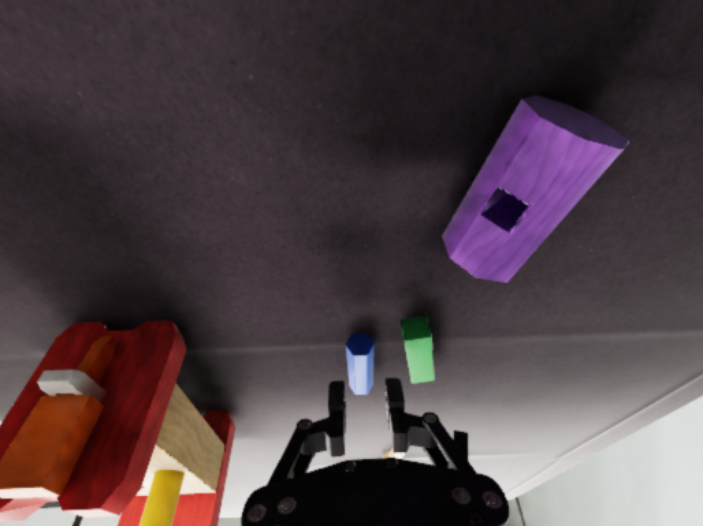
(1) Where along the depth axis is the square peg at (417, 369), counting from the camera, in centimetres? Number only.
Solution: 20.3
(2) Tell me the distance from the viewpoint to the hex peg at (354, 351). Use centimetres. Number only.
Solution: 19.0
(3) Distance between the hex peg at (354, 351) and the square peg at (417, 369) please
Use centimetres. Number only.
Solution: 4.3
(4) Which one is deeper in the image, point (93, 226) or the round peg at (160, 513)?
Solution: round peg at (160, 513)
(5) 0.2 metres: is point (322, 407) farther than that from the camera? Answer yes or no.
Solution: yes
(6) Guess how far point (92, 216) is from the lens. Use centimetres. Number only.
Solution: 13.3
